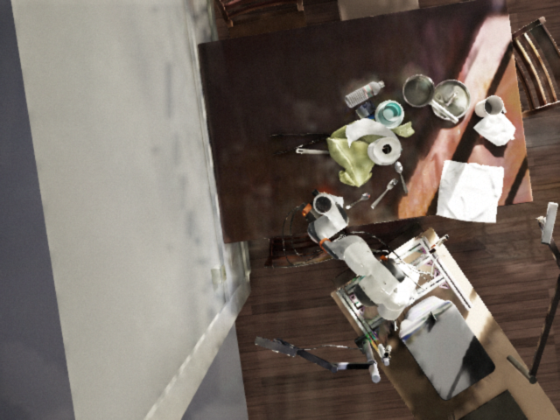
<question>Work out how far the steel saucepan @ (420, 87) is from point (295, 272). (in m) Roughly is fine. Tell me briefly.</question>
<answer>~1.4 m</answer>
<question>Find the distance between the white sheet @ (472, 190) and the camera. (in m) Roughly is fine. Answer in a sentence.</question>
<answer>The depth is 3.1 m.</answer>
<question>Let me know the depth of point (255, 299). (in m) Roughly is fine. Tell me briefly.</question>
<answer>4.0 m from the camera.</answer>
